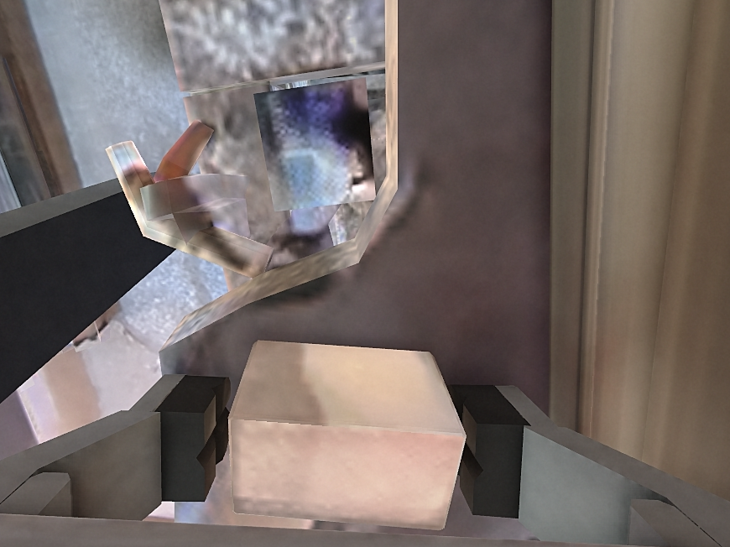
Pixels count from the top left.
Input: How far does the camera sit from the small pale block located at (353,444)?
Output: approx. 5.9 centimetres
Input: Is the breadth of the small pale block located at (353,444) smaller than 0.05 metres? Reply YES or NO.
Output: YES
